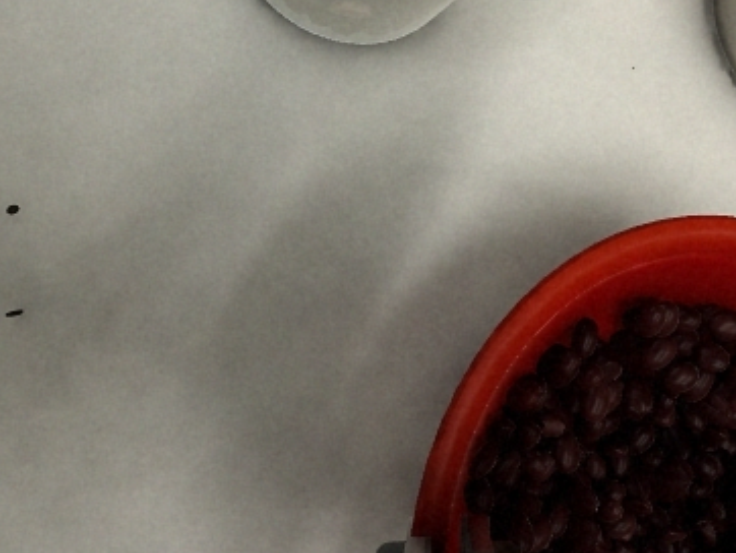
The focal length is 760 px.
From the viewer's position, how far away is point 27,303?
211mm

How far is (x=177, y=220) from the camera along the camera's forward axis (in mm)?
220

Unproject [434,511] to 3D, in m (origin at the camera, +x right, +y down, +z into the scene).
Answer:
(0.014, 0.048, 0.159)

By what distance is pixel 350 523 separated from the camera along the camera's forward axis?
0.227 m

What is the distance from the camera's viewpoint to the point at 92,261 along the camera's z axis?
21.5 cm

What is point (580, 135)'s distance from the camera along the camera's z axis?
0.816ft

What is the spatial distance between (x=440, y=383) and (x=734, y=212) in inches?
4.99

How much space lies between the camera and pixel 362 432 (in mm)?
229

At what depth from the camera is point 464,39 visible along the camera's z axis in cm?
24.1

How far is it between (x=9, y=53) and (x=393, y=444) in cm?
15.0

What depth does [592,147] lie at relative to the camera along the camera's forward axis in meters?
0.250

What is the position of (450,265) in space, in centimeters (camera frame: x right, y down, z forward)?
(2.6, -0.4, 23.7)

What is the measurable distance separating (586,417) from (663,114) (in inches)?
4.64

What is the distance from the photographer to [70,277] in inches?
8.39

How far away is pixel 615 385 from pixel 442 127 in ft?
0.311

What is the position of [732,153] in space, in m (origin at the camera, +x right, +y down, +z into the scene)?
(0.133, -0.045, 0.263)

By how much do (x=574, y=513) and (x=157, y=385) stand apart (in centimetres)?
11.9

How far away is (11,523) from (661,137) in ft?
0.744
